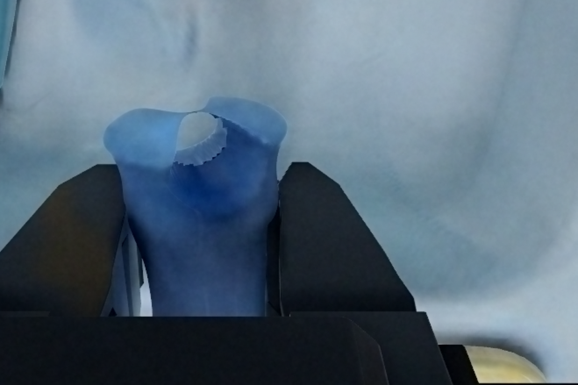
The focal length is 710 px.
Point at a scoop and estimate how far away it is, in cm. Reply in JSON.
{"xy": [214, 197], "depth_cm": 9.2}
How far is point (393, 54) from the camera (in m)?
0.210
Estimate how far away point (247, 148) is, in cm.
9.6
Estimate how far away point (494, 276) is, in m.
0.183
